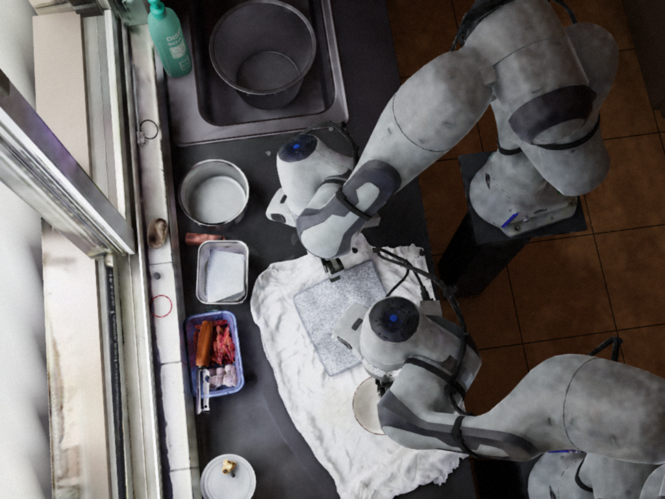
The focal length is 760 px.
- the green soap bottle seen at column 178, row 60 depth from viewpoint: 160 cm
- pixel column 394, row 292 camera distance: 155 cm
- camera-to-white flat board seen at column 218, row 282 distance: 151 cm
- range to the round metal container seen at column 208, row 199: 160 cm
